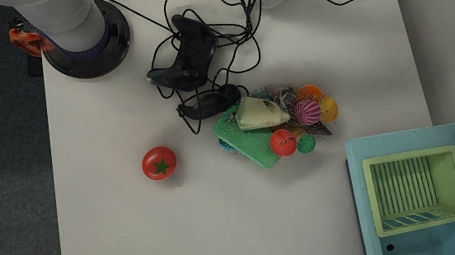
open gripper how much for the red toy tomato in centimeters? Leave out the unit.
6
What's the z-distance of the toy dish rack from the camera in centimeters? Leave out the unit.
64
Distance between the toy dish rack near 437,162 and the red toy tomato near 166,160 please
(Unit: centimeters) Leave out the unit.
51
